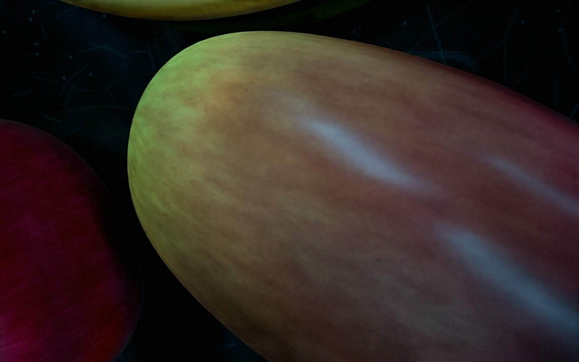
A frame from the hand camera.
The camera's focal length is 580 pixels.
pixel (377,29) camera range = 13.8 cm
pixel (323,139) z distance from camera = 8.3 cm
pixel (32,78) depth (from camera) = 15.3 cm
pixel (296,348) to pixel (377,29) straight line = 7.9 cm
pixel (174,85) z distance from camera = 9.7 cm
